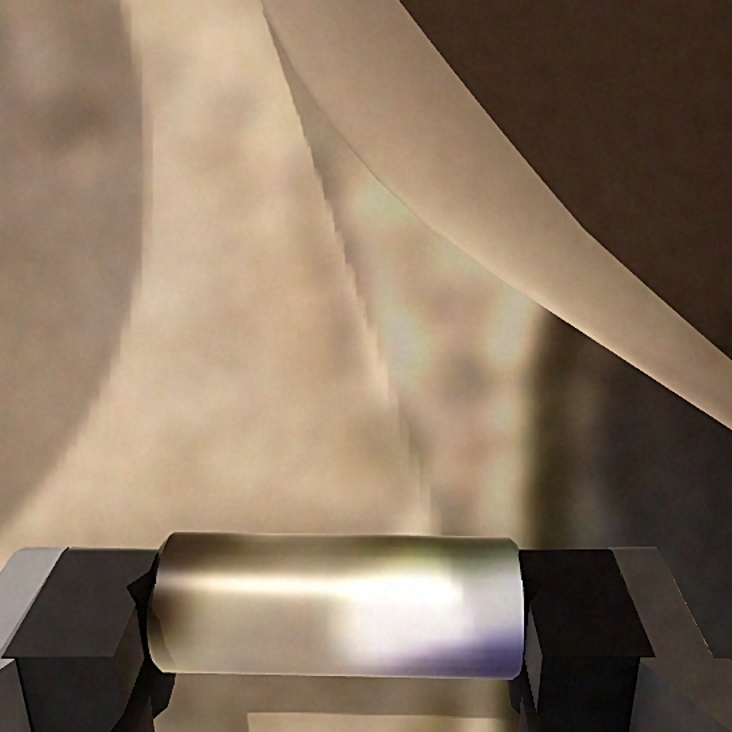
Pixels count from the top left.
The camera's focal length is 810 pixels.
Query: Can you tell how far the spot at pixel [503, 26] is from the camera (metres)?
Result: Approximately 0.087 m.
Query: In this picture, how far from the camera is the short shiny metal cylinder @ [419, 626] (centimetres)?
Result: I'd say 7.9 cm.
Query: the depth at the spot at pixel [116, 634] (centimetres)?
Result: Its depth is about 7.3 cm.
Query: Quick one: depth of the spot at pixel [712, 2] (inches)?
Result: About 3.3 in.
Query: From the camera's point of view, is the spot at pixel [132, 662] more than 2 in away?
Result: yes
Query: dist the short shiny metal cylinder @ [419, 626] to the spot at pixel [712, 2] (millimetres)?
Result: Around 72 mm.
